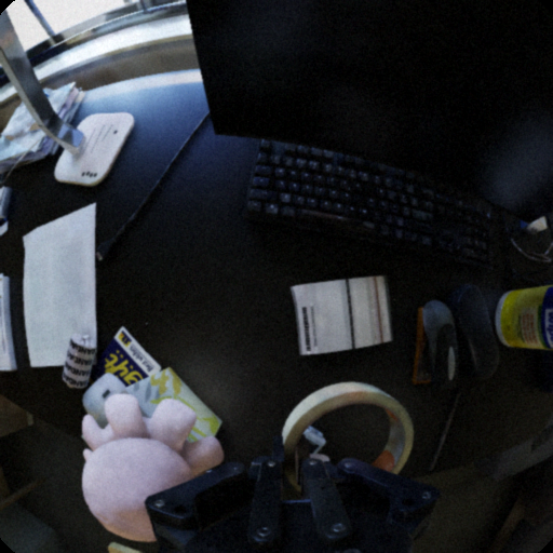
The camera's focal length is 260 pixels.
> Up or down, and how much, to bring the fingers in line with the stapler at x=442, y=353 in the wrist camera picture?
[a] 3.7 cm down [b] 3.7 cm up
b
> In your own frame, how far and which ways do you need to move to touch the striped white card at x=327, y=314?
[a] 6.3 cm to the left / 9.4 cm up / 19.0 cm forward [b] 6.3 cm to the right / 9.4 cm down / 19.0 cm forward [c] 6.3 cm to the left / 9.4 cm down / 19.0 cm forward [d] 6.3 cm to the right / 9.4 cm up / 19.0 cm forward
d
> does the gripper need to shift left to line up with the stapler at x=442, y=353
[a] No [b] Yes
a
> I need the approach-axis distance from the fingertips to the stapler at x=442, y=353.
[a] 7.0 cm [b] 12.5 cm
b
